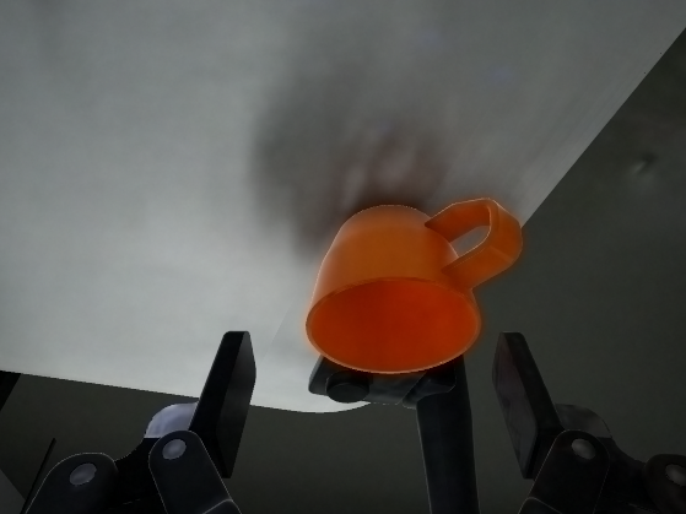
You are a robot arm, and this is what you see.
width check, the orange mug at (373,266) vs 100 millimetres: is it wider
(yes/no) No.
